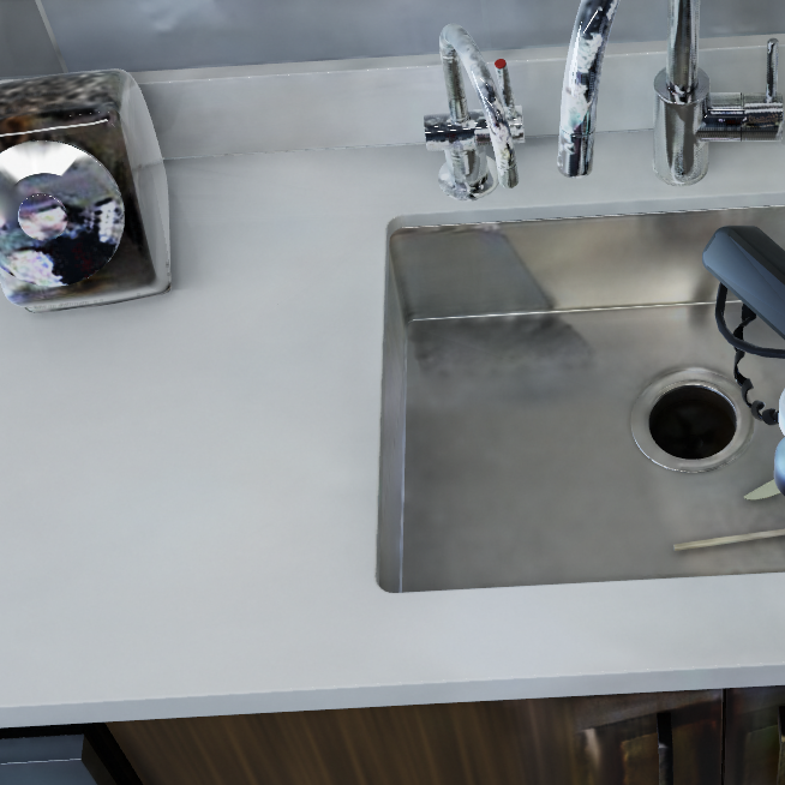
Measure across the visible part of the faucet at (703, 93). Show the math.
Physical size ≈ 12.5 cm
Opposite edges: (652, 93), (782, 93)
Apparent size = 782 - 652 = 130 px
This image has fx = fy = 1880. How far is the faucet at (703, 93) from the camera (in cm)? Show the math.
Distance from the camera = focal length · physical size / apparent size = 1880 · 12.5 / 130 = 180.8 cm
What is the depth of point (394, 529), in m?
1.751
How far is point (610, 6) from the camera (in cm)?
143.5
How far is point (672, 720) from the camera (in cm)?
162.5
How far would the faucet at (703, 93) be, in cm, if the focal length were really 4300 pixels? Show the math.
Distance from the camera = focal length · physical size / apparent size = 4300 · 12.5 / 130 = 413.5 cm
